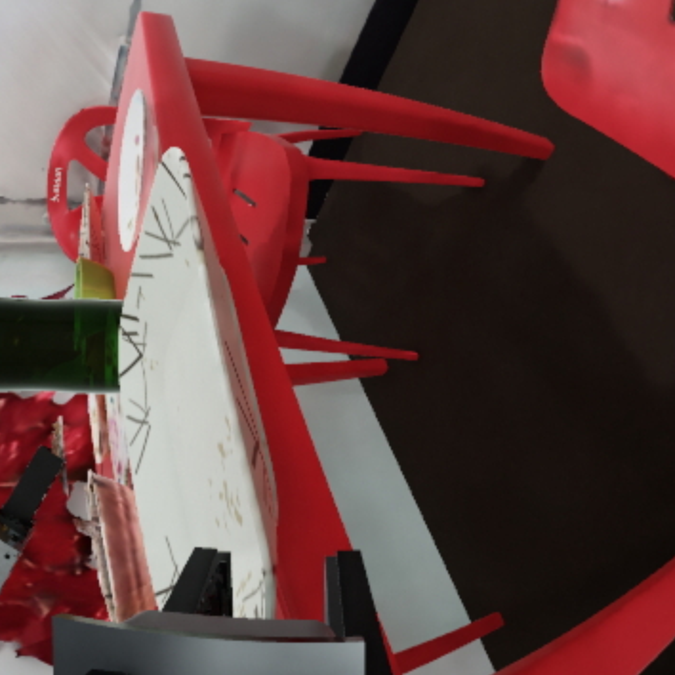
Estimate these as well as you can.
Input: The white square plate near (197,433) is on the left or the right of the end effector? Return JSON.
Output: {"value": "left"}
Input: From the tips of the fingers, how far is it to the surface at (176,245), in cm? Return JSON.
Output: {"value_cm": 17.3}
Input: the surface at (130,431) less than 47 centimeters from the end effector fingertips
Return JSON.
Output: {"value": true}
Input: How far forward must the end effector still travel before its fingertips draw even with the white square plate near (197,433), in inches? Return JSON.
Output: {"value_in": 4.8}
